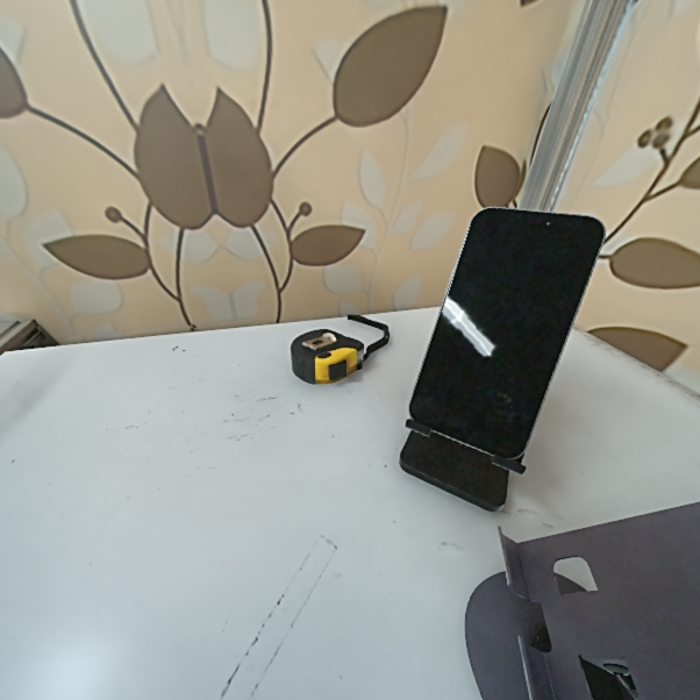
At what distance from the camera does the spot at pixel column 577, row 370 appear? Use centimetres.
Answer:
33.8
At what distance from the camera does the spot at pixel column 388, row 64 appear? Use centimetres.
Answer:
34.5
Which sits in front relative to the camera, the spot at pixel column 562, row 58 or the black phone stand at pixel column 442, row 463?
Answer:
black phone stand at pixel column 442, row 463
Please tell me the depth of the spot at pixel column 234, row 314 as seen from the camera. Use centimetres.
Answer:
44.7
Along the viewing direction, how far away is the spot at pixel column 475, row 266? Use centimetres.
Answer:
19.4
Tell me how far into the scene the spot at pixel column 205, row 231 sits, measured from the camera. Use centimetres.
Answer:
37.8
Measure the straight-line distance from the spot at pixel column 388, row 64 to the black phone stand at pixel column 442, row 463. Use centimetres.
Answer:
42.4
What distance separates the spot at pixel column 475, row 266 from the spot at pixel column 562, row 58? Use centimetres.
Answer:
42.0
